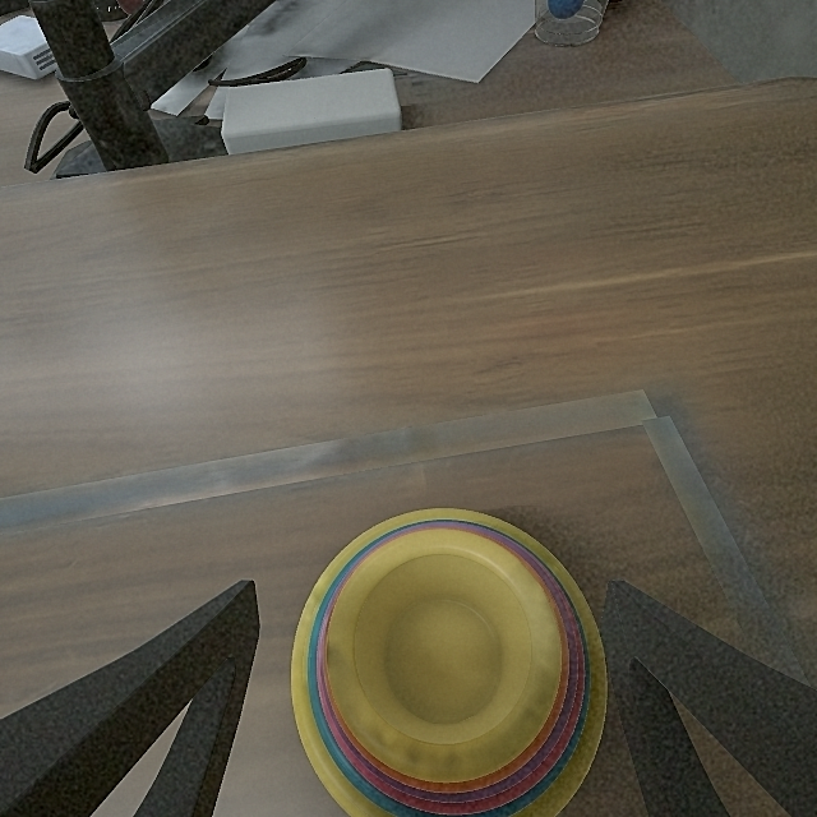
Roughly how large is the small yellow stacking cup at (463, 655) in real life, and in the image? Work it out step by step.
Physical size ≈ 5.5 cm
Opposite edges: (326, 655), (561, 655)
Apparent size = 561 - 326 = 235 px
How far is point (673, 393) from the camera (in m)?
0.24
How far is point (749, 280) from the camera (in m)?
0.28
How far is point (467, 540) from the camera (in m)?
0.14
